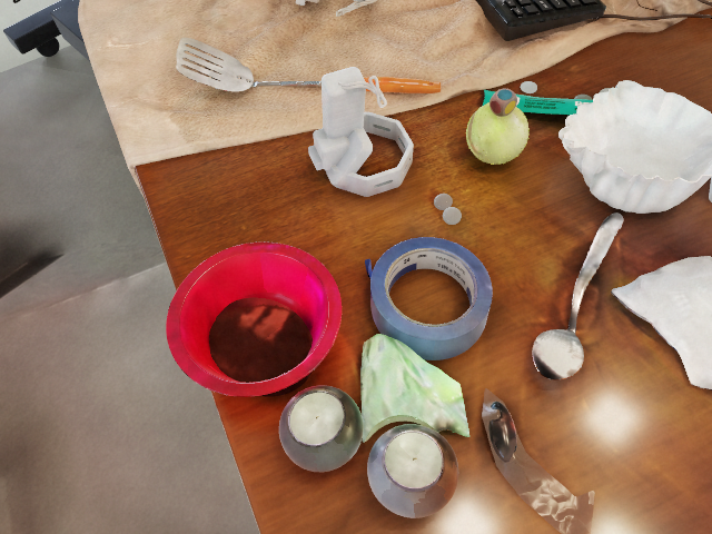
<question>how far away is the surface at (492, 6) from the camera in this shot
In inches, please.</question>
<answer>28.8 inches.</answer>
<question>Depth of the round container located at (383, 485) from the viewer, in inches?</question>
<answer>16.8 inches.</answer>
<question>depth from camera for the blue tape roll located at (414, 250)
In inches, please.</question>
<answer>22.0 inches.</answer>
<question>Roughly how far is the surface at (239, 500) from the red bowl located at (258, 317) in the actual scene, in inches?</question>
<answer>32.0 inches.</answer>
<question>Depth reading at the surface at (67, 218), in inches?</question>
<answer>63.7 inches.</answer>
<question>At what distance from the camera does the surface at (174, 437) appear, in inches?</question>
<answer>51.0 inches.</answer>
